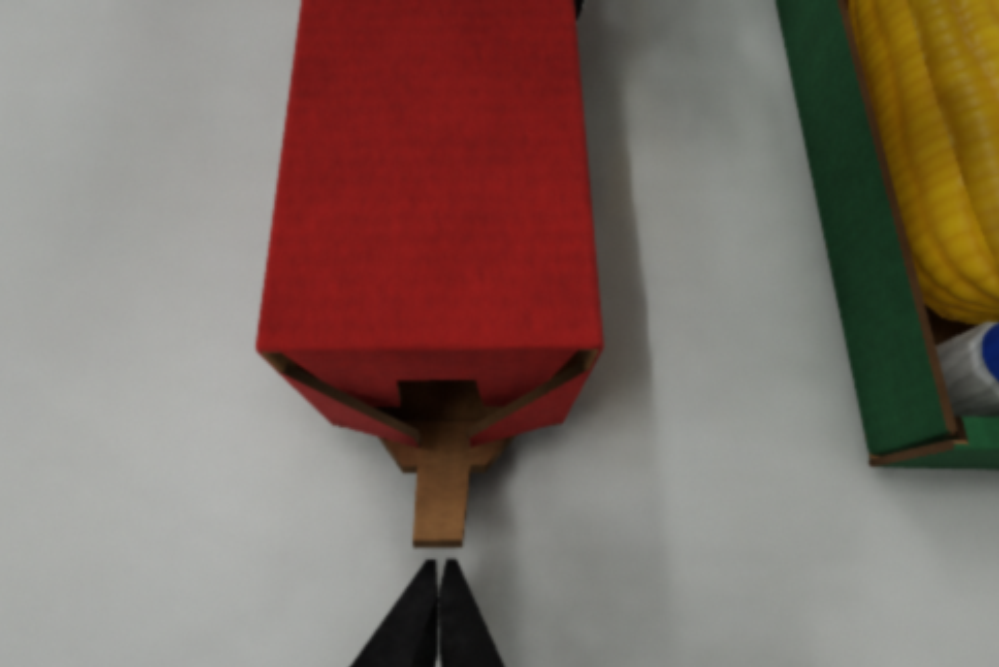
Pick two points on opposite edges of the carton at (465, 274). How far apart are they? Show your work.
Physical size: about 7.0 cm
Edges: (264, 274), (598, 274)
Apparent size = 598 - 264 = 334 px
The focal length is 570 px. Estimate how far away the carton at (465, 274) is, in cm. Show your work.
Depth = focal length * physical size / apparent size = 570 * 7.0 / 334 = 11.9 cm
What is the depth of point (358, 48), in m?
0.139
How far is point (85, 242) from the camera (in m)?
0.198
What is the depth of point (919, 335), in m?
0.150
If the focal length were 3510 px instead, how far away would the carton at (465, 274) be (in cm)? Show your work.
Depth = focal length * physical size / apparent size = 3510 * 7.0 / 334 = 73.6 cm
